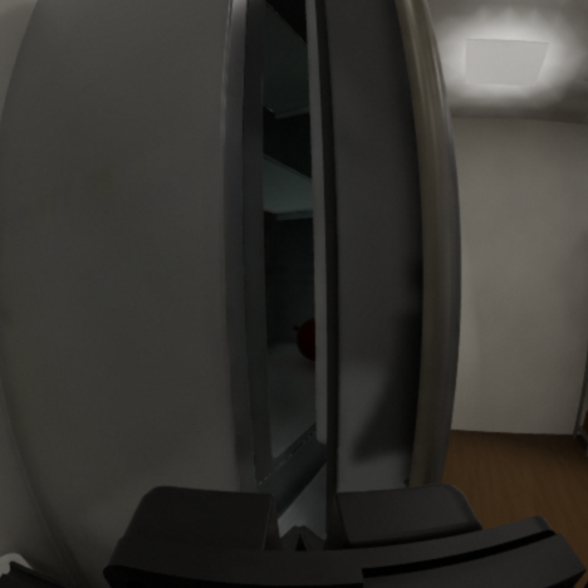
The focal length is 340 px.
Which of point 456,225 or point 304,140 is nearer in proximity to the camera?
point 456,225

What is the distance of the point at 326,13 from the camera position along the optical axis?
0.149m

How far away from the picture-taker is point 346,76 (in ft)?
0.484

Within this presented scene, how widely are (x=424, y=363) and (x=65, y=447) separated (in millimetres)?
381

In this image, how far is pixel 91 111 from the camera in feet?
0.785

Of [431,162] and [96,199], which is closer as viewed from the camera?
[431,162]

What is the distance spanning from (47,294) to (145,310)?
6.36 inches

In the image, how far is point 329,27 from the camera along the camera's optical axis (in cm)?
14.8

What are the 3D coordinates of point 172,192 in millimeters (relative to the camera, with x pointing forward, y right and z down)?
(198, -74, -63)

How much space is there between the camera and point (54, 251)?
0.270 meters

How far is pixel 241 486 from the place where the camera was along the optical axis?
7.73 inches

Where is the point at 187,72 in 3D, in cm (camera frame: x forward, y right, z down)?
(19.0, -7.0, -14.8)

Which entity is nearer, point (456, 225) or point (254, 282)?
point (456, 225)

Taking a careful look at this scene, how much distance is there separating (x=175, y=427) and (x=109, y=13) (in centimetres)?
39.4

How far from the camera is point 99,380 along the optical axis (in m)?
0.248

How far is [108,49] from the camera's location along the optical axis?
0.231 meters
